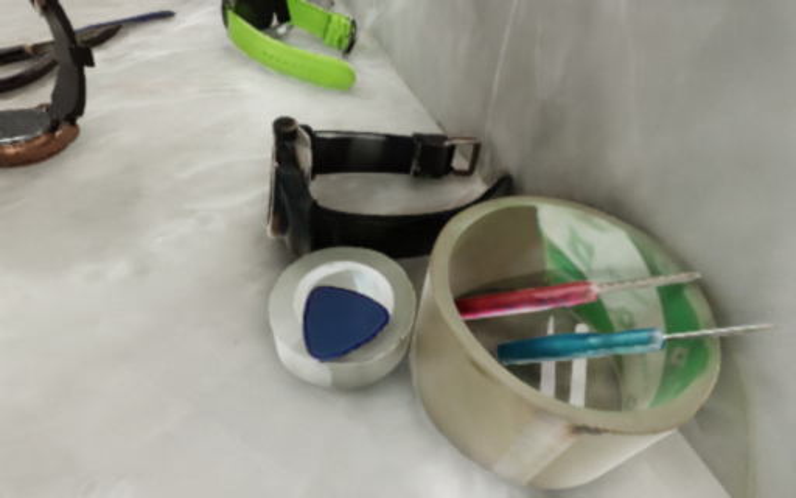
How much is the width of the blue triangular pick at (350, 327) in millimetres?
28 mm
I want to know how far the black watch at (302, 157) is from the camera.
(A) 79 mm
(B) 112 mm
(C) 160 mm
C
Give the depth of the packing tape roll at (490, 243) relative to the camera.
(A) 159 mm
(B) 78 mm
A
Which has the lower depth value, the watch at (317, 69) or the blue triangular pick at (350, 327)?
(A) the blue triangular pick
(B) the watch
A
